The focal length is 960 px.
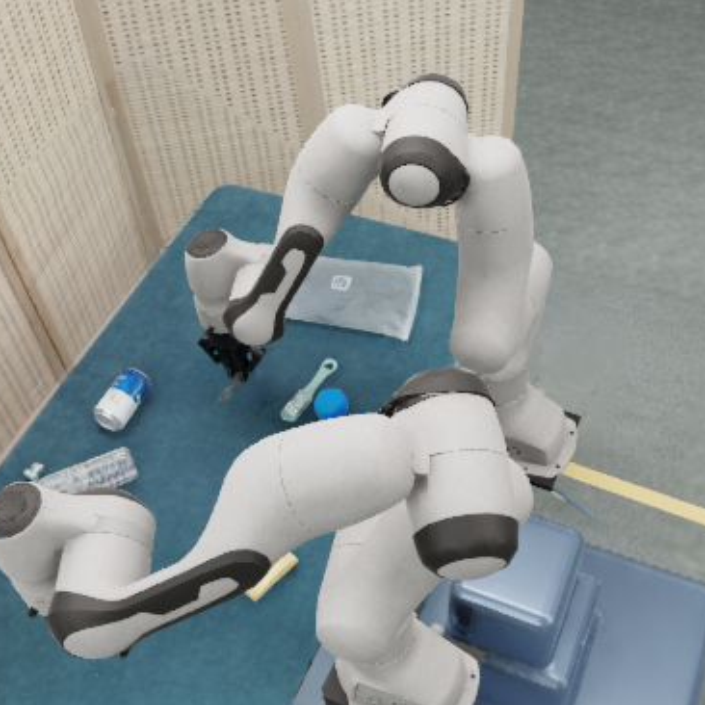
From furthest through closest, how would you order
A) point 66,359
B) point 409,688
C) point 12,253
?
1. point 66,359
2. point 12,253
3. point 409,688

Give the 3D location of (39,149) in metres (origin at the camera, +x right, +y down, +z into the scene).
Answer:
(-0.700, -0.454, 2.142)

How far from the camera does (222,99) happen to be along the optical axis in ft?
7.919

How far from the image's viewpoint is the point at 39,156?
84.55 inches

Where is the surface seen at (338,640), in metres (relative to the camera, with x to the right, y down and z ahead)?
(-0.018, 0.351, 1.160)

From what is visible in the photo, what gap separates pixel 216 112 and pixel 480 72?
67.3 cm

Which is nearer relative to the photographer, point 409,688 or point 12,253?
point 409,688

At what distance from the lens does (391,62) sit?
7.895ft

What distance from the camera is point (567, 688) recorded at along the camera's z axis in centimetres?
162.5

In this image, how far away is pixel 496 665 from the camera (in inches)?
65.05

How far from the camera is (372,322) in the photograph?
77.35 inches

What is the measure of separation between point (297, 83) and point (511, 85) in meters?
0.550

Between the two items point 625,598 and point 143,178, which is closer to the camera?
point 625,598

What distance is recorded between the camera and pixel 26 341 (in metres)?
2.251

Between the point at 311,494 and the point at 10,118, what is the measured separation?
57.38 inches

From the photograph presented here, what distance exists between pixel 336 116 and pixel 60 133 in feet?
3.644

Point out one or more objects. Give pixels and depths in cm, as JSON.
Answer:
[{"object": "mint green brush", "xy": [289, 413], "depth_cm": 183.6}, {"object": "translucent plastic bag", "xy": [368, 284], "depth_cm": 202.8}]

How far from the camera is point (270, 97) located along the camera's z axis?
2431 millimetres
